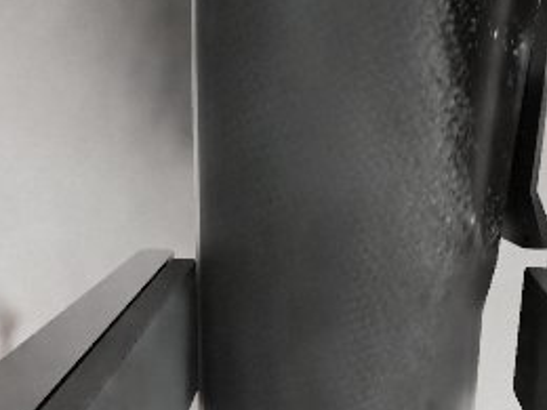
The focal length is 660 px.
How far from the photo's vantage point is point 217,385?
74 millimetres

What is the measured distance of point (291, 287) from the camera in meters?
0.07

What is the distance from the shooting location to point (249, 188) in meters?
0.07

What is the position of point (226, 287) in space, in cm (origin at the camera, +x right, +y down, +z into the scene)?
(-0.5, 0.9, 7.0)

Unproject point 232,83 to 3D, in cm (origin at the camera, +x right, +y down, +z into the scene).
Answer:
(-0.4, -1.2, 6.6)

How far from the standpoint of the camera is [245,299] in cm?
6.8

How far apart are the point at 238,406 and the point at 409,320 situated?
2.1cm

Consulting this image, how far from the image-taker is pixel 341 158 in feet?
0.20

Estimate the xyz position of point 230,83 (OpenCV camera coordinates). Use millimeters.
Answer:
(-4, -12, 67)

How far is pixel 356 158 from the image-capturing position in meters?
0.06

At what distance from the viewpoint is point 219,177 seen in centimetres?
7.0

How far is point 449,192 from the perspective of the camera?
65mm

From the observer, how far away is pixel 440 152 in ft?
0.21
